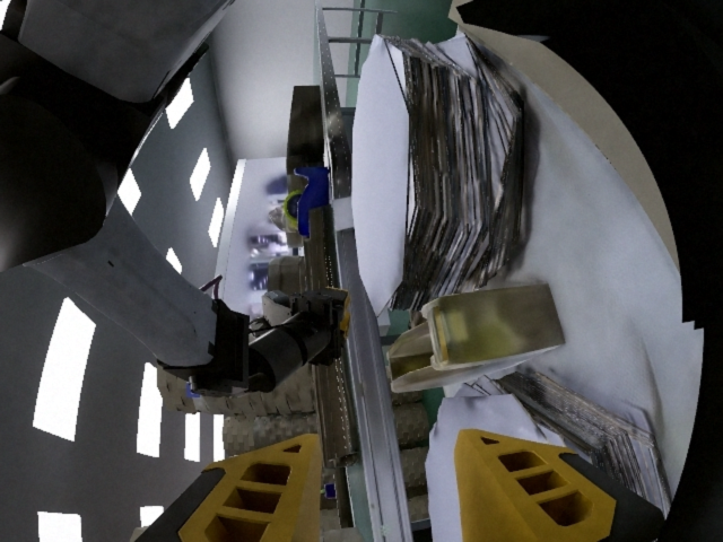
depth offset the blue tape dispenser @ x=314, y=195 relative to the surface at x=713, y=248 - 88.1 cm
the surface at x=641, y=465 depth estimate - 12.4 cm
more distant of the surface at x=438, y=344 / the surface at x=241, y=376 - the surface at x=241, y=376
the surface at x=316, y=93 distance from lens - 137.5 cm
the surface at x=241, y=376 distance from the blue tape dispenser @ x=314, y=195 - 68.7 cm
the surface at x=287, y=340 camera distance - 33.3 cm
